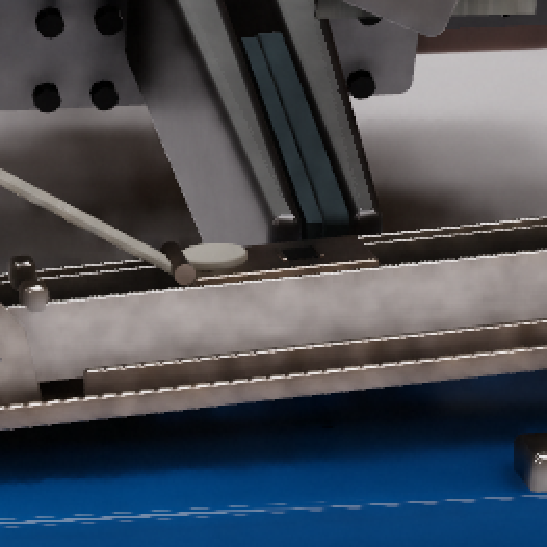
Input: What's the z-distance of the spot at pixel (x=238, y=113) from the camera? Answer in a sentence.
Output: That's 42.6 centimeters.
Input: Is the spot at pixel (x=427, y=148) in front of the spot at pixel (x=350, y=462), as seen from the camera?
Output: no
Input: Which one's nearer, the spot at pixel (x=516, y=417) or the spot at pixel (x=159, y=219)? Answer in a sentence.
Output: The spot at pixel (x=516, y=417) sits closer.
